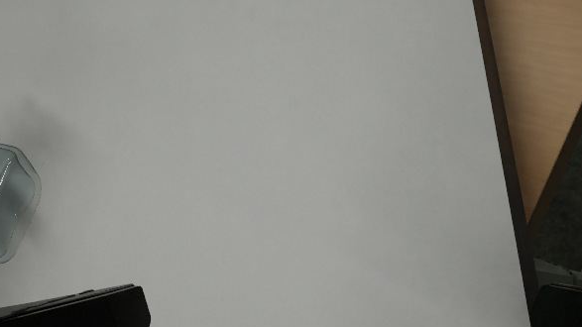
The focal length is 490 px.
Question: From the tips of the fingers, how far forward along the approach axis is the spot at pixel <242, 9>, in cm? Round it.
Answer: 18 cm

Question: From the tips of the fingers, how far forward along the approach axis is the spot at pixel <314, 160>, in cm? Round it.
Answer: 10 cm

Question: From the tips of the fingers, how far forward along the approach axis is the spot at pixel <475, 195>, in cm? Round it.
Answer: 6 cm

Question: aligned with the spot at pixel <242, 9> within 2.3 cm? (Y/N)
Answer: N

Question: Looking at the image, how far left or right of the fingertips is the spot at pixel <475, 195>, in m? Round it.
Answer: Right: 0.05 m

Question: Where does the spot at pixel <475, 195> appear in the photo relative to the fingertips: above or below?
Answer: Above

